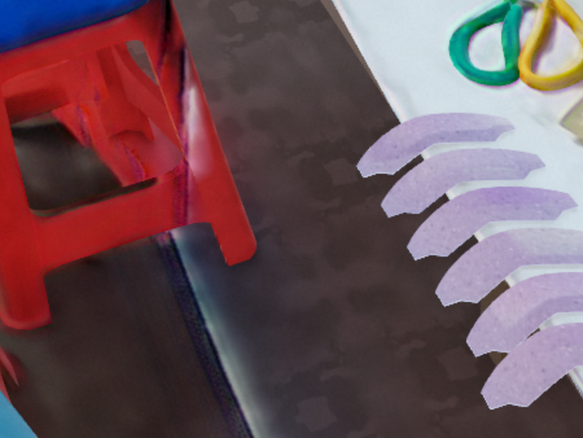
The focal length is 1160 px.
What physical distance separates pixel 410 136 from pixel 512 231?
4.46 inches

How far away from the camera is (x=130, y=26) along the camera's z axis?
1423 millimetres

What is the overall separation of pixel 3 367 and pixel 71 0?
524 mm

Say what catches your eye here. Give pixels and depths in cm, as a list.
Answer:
- green yellow scissors (521, 71): 85.7 cm

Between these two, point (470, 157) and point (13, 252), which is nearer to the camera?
point (470, 157)

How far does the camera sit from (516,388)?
2.161ft

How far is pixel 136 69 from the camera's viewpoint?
5.737 ft

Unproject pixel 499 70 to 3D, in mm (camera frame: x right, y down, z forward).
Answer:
(152, -108, 858)

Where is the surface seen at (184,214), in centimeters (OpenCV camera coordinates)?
(-14.9, -0.6, 161.4)

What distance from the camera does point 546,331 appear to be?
27.00 inches

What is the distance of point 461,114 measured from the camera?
0.829m

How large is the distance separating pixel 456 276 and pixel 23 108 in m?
1.211

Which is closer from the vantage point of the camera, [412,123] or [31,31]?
[412,123]

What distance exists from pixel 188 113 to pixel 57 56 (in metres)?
0.198

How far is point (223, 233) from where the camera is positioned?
5.449 ft

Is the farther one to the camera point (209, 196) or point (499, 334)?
point (209, 196)

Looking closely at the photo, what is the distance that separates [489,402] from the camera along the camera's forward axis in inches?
25.72

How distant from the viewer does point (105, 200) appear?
1.553 meters
